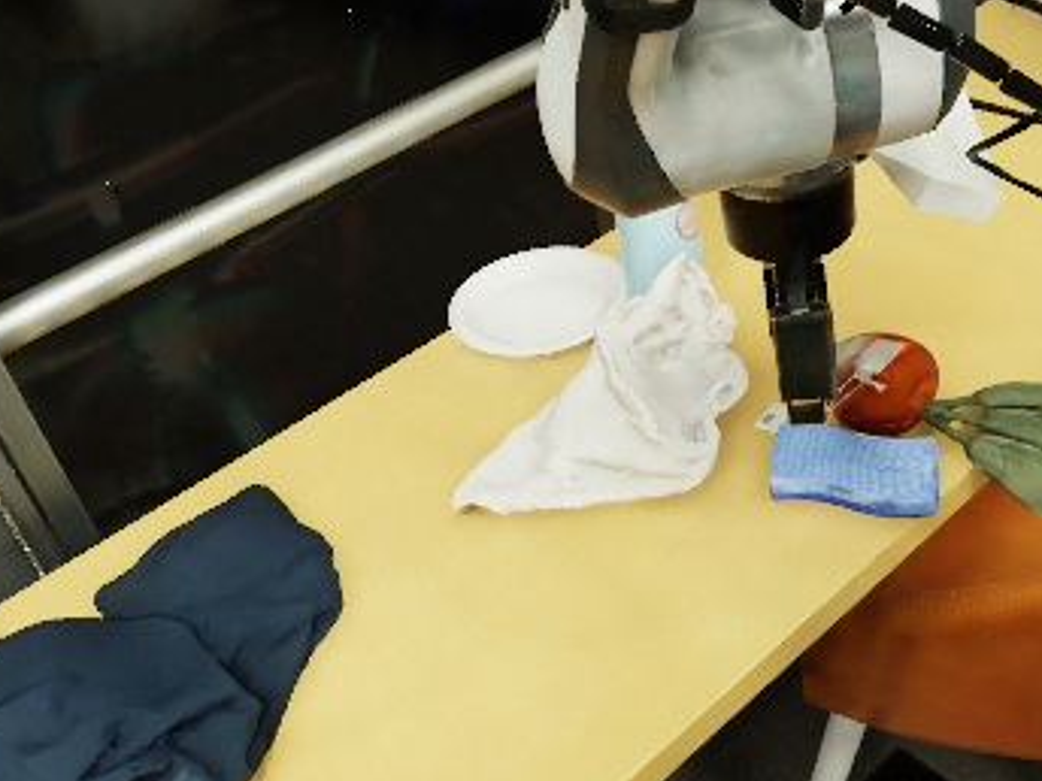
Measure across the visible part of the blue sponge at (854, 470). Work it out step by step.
True span ≈ 11.1 cm
Opposite edges: (769, 460), (938, 480)
Apparent span = √((938 - 769)² + (480 - 460)²) = 170 px
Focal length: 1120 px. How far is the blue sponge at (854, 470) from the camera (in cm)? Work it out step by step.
Depth = focal length · true span / apparent span = 1120 · 11.1 / 170 = 73.1 cm
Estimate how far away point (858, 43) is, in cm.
43.8
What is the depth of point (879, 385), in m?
0.771
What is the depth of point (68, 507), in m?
0.931
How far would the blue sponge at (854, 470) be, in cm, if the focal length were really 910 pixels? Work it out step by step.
Depth = focal length · true span / apparent span = 910 · 11.1 / 170 = 59.4 cm
